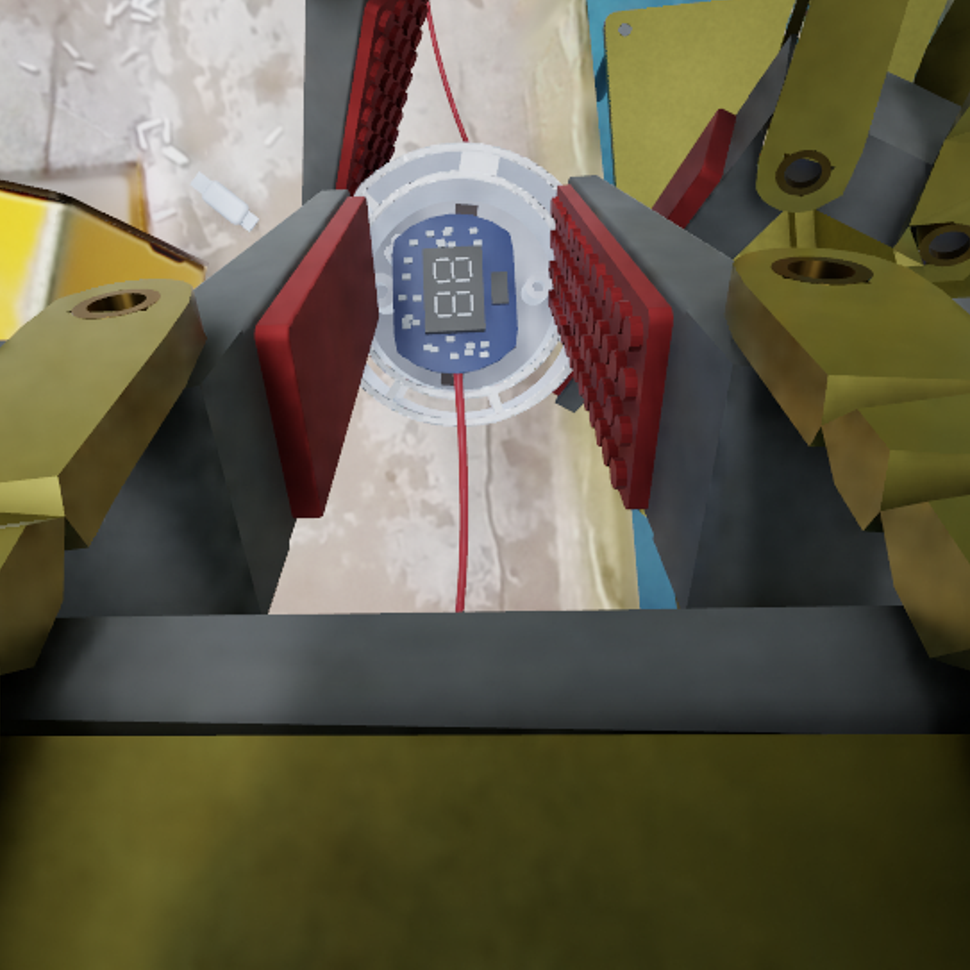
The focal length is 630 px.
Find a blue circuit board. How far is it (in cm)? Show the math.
Location: (445, 265)
Edges: (452, 214), (456, 373)
Size in pixels = √((456 - 452)² + (373 - 214)²) = 159 px
Actual size ≈ 3.1 cm
Depth = focal length × actual size / size in pixels = 630 × 3.1 / 159 = 12.3 cm
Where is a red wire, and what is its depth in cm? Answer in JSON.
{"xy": [459, 442], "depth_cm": 11.7}
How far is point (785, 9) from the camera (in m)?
0.611
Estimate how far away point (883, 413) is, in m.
0.027
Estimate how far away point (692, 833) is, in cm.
1.7
